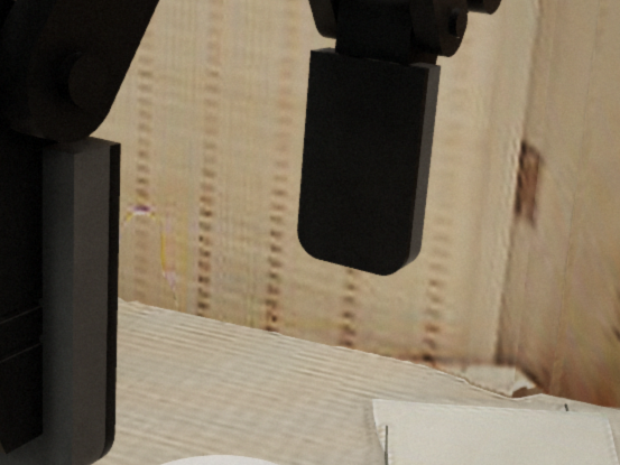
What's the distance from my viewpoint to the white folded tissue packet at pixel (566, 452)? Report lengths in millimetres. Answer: Roughly 544 millimetres.
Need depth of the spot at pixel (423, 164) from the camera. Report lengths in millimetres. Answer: Roughly 174 millimetres.
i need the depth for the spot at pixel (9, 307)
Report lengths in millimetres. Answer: Roughly 102 millimetres.
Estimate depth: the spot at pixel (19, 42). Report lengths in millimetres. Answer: Roughly 91 millimetres.
